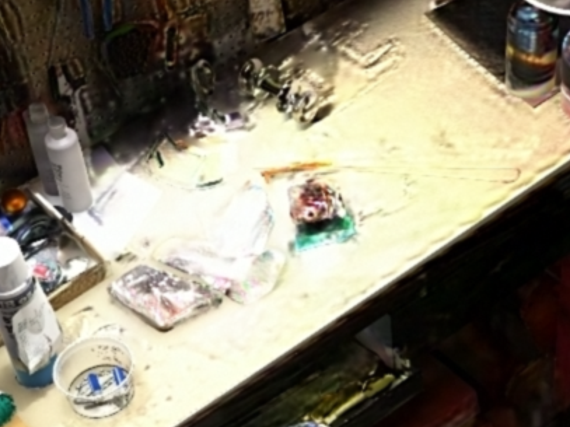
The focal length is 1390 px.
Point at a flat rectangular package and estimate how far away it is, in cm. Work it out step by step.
Pixel: (158, 305)
Endpoints: (110, 284), (200, 314)
Span in the image = √((200 − 110)² + (314 − 284)²) = 95 px
Real span ≈ 14.9 cm
Depth = focal length × real span ÷ span in the image = 1390 × 14.9 ÷ 95 = 218.0 cm
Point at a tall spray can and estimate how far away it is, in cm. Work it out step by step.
Pixel: (27, 338)
Endpoints: (5, 344), (60, 325)
Span in the image = √((60 − 5)² + (344 − 325)²) = 58 px
Real span ≈ 8.3 cm
Depth = focal length × real span ÷ span in the image = 1390 × 8.3 ÷ 58 = 198.9 cm
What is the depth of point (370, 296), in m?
2.09
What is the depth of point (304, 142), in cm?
233.7
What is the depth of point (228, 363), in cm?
202.4
